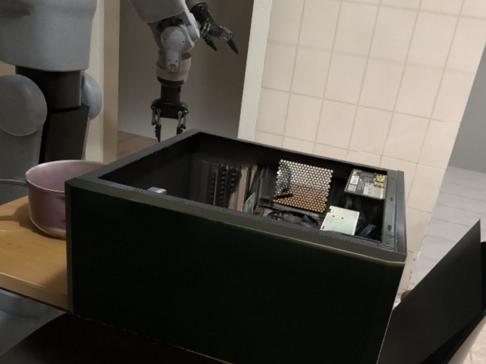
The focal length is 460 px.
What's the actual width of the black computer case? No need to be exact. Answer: 16 inches
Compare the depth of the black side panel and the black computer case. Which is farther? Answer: the black side panel
